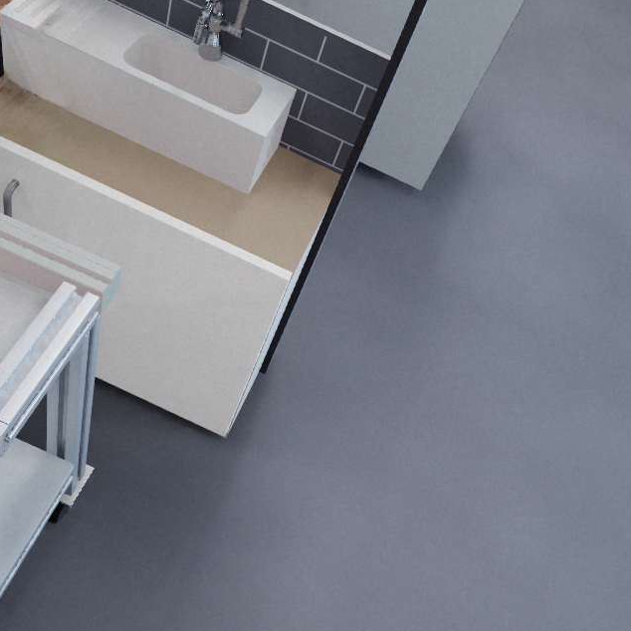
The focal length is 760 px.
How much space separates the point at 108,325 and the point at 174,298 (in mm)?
157

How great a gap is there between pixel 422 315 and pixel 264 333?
0.618 m

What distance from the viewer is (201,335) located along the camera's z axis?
3.485 feet

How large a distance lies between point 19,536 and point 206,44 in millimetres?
641

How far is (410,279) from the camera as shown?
1.609m

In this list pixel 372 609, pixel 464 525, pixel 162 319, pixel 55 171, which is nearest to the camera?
pixel 55 171

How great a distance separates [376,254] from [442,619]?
74.6cm

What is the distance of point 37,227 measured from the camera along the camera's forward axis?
1.009m

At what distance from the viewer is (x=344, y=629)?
1144 millimetres

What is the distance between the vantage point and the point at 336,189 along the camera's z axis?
1.011m

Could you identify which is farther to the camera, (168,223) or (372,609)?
(372,609)

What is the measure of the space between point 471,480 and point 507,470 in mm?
81

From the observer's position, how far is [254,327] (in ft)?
3.315

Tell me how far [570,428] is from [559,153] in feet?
2.830

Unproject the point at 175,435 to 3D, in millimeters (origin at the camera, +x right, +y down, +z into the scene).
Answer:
(-229, 196, 1251)

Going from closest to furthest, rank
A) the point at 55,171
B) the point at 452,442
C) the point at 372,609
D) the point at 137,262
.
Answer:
the point at 55,171
the point at 137,262
the point at 372,609
the point at 452,442

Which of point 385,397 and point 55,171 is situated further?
point 385,397

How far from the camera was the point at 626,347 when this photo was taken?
65.80 inches

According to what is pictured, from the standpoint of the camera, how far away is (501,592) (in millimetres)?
1249

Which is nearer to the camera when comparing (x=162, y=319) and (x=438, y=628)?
(x=162, y=319)

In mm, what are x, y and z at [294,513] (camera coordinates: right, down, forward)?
(-34, 318, 1230)

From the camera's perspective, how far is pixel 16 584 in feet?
3.458

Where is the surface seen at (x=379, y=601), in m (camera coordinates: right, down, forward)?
(0.099, 0.444, 1.184)
